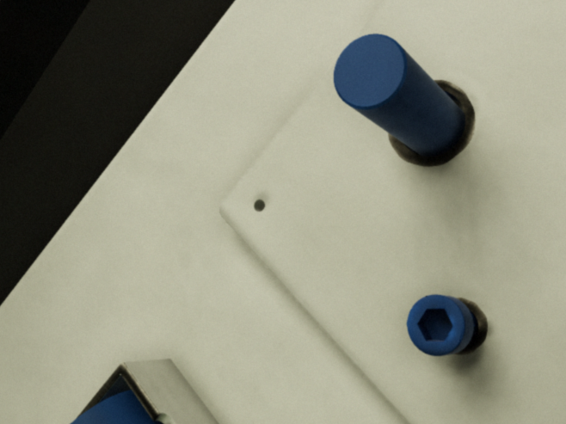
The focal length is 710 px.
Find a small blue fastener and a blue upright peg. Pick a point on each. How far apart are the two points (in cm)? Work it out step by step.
Small blue fastener: pixel (440, 330), depth ≈ 15.0 cm
Blue upright peg: pixel (426, 111), depth ≈ 15.0 cm
Gap in the image plane ≈ 4.7 cm
Depth gap = 15.0 - 15.0 = 0.0 cm
Distance = √(gap in the image plane² + depth gap²) = √(4.7² + 0.0²) = 4.7 cm
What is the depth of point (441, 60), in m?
0.178
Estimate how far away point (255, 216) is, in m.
0.192
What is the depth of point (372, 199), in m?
0.178
